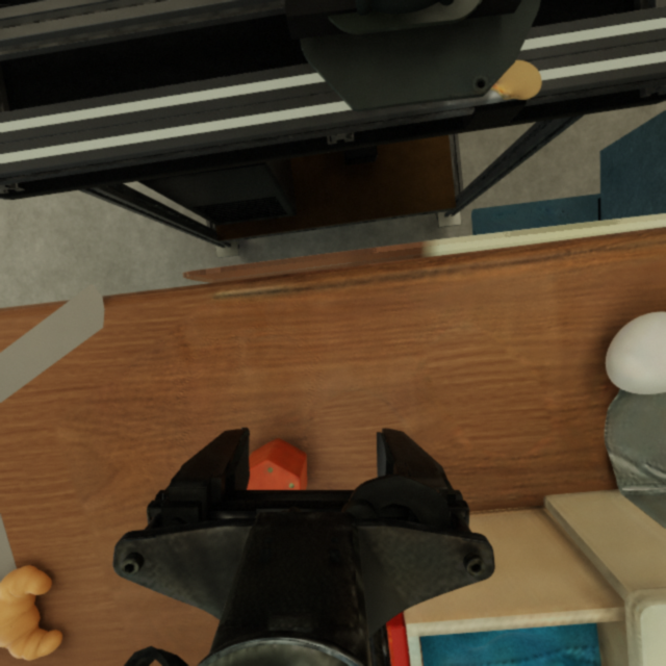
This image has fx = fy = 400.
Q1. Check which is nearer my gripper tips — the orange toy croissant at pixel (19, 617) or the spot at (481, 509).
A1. the spot at (481, 509)

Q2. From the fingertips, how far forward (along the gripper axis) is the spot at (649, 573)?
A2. That'd be 13 millimetres.

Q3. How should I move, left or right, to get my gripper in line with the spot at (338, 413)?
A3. Pretty sure it's right.

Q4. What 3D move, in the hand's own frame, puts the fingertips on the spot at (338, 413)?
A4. Move 12 millimetres to the right, 18 millimetres down and 102 millimetres forward.

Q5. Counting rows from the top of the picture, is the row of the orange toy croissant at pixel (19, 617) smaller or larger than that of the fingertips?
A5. The row number is larger for the orange toy croissant at pixel (19, 617).

